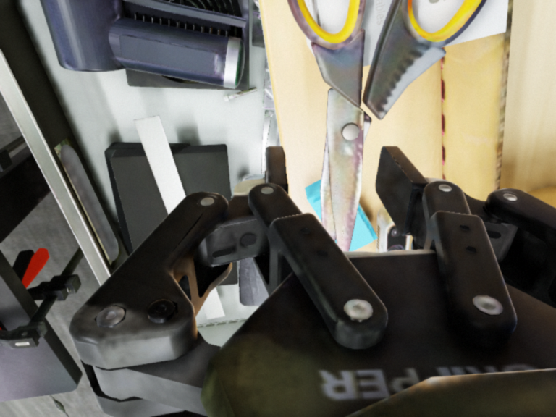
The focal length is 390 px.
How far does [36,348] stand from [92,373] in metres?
0.656

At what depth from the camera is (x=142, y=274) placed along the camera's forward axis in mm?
87

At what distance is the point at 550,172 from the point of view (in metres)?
0.311

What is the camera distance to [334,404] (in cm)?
6.4

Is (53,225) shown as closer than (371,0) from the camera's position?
No

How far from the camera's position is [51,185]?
0.389m

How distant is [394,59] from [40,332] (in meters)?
0.601

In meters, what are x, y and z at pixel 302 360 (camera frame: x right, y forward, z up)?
(0.005, 0.071, -0.028)

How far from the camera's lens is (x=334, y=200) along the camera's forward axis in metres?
0.210

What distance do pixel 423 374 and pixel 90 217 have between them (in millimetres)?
449

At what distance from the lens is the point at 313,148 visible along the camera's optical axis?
0.296 metres

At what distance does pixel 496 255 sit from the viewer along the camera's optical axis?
0.125 metres

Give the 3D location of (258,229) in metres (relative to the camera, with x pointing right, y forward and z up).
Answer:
(-0.006, 0.121, -0.006)

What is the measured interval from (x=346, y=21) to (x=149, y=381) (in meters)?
0.154

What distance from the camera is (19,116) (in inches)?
13.86

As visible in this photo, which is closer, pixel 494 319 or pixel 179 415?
pixel 494 319

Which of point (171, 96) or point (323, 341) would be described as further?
point (171, 96)

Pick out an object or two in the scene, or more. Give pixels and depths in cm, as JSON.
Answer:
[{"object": "white strip", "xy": [157, 158], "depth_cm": 41.2}, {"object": "scissors", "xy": [338, 195], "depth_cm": 20.8}]
